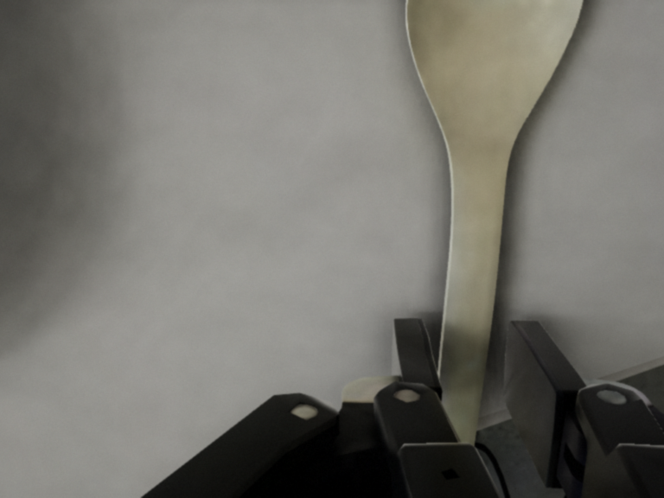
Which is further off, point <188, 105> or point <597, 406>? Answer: point <188, 105>
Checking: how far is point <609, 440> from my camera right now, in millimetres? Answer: 109 mm
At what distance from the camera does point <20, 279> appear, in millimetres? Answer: 171 mm
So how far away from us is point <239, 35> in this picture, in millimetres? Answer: 152 mm
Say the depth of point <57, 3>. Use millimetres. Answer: 151 mm
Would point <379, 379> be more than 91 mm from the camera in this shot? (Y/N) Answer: Y
